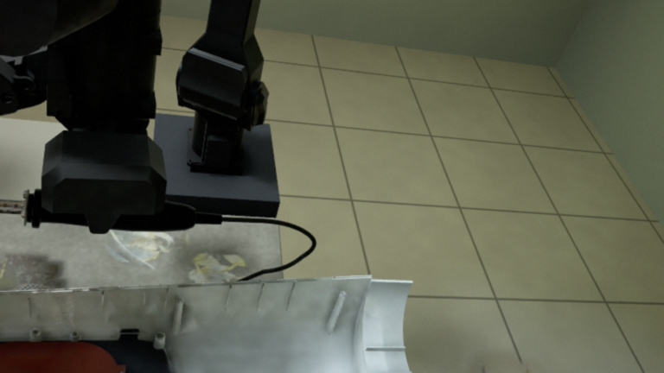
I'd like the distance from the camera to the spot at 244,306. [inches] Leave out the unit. 23.0
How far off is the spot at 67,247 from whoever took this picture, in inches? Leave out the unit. 25.2
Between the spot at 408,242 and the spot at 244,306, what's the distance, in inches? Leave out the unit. 50.0
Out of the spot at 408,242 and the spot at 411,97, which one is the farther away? spot at 411,97
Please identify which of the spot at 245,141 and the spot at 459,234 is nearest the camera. spot at 245,141
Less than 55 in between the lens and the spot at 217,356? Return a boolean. true
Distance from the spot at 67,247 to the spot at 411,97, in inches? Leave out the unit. 72.0
